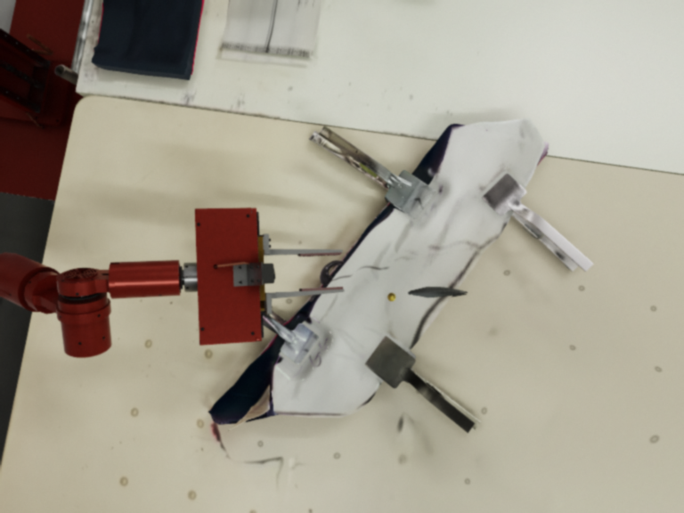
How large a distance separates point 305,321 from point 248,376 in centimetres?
11.2

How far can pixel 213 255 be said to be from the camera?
27.40 inches

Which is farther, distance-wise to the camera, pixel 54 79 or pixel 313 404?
pixel 54 79

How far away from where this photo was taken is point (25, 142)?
154.6 cm

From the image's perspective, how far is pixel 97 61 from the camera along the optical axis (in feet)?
3.072

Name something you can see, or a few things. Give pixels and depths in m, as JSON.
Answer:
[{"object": "silver clamp", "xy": [509, 199], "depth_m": 0.828}, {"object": "metal clamp", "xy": [392, 366], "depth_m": 0.827}]

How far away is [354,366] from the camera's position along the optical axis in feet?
2.727

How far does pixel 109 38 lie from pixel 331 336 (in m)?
0.614

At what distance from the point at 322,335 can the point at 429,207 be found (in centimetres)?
24.3

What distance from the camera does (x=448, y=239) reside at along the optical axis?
32.25 inches

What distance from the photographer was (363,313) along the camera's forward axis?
2.713 feet

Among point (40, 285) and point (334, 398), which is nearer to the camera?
point (40, 285)

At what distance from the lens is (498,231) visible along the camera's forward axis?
82.4 cm

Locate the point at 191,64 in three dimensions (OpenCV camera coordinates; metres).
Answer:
(-0.243, -0.309, 0.934)

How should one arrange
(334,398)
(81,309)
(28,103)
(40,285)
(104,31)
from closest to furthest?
(81,309) < (40,285) < (334,398) < (104,31) < (28,103)

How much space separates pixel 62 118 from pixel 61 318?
1052mm

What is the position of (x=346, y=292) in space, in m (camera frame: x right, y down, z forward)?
(0.006, 0.052, 0.830)

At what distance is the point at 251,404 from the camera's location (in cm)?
83.6
